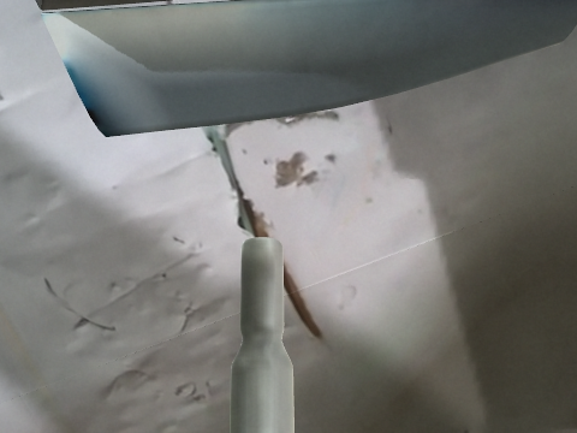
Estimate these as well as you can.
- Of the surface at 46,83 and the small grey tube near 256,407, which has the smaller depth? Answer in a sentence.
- The small grey tube near 256,407 is nearer the lens.
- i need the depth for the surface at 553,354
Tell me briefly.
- Roughly 255 mm from the viewpoint.
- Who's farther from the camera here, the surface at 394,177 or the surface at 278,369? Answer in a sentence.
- My answer is the surface at 394,177.
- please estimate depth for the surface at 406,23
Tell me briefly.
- 95 mm or so.
